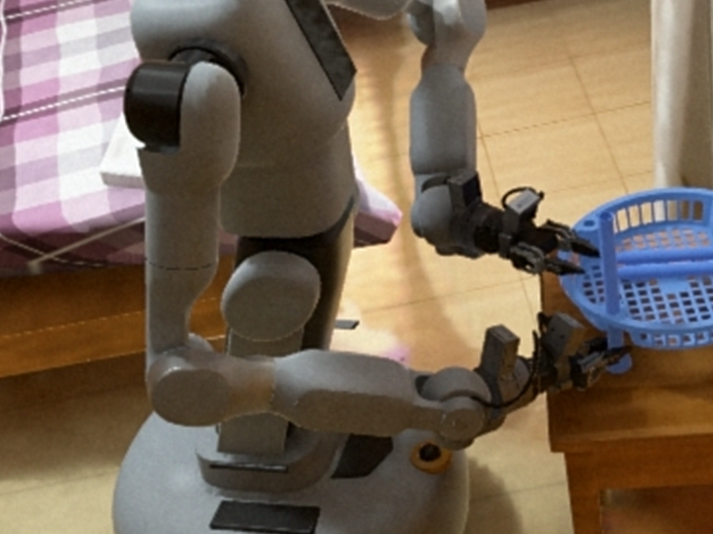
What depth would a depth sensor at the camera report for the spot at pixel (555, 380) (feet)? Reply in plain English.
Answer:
The range from the camera to the spot at pixel (555, 380) is 5.7 ft.
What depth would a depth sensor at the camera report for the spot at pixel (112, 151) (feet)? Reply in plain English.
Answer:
The range from the camera to the spot at pixel (112, 151) is 7.9 ft.
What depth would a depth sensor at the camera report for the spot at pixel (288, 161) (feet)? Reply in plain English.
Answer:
The range from the camera to the spot at pixel (288, 161) is 5.5 ft.
